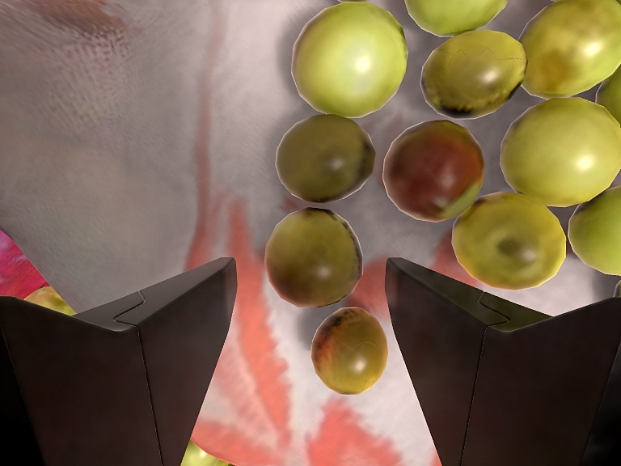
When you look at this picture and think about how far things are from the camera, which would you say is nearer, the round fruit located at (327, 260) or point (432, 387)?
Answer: Point (432, 387).
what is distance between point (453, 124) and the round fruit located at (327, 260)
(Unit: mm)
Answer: About 57 millimetres.
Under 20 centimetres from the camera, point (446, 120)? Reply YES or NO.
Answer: YES.
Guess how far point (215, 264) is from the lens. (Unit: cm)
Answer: About 9.7 centimetres.
